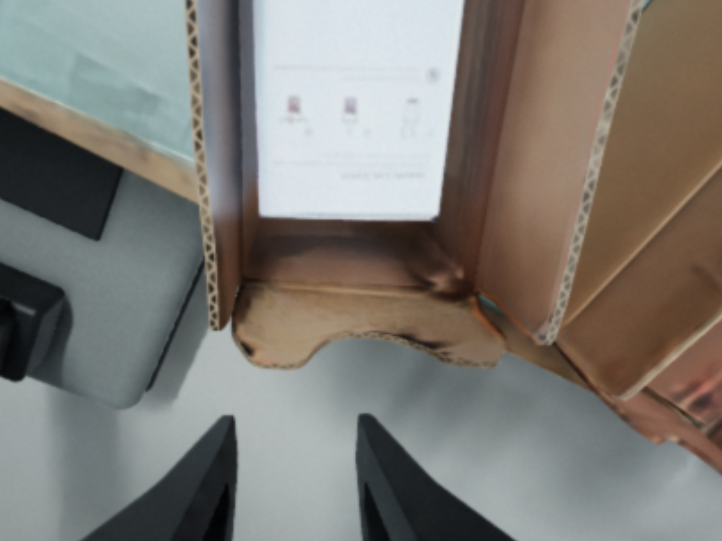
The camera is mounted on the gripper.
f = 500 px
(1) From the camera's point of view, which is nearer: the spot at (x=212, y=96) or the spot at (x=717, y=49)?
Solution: spot at (x=212, y=96)
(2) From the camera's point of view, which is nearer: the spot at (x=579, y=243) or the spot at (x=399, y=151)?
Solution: spot at (x=579, y=243)
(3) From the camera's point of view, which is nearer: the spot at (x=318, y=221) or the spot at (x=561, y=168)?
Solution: spot at (x=561, y=168)
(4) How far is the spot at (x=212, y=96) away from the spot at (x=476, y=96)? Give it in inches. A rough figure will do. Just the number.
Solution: 5
